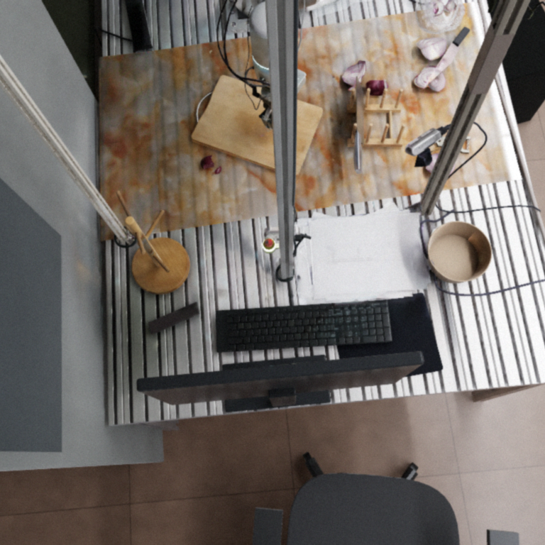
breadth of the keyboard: 0.11 meters
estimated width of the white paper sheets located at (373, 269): 0.21 meters
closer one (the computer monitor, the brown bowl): the computer monitor
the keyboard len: 0.46 meters
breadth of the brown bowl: 0.16 meters
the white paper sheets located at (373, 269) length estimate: 0.30 meters
